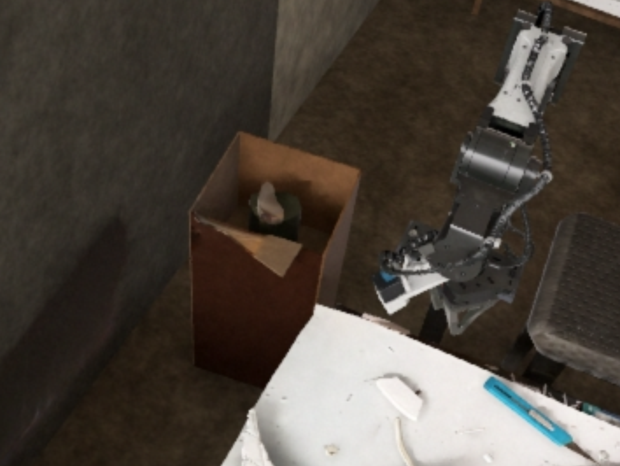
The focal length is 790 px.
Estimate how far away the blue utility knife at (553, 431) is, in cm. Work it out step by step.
Physical span ≈ 18.5 cm
Endpoints: (487, 381), (593, 462)
Span in pixels = sqrt((593 - 487)^2 + (462 - 381)^2) = 133 px
Distance from the camera = focal length * physical span / span in pixels = 790 * 18.5 / 133 = 109.9 cm
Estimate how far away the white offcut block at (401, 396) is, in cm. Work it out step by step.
Physical span ≈ 7.0 cm
Endpoints: (383, 378), (418, 413)
Span in pixels = sqrt((418 - 383)^2 + (413 - 378)^2) = 49 px
Distance from the camera = focal length * physical span / span in pixels = 790 * 7.0 / 49 = 112.9 cm
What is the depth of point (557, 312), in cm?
129.8
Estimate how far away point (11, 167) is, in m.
1.087
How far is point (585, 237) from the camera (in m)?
1.423
